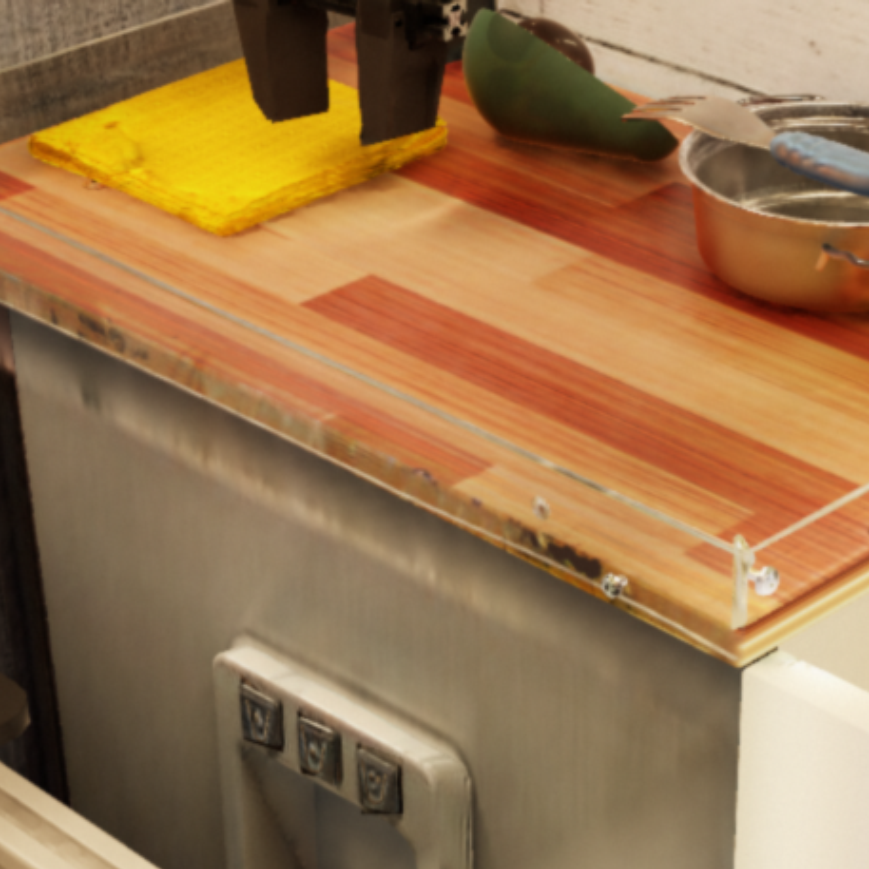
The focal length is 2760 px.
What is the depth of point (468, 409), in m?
0.773
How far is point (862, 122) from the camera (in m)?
0.869
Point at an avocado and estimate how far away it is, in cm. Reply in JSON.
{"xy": [544, 80], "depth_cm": 90.1}
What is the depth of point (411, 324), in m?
0.819
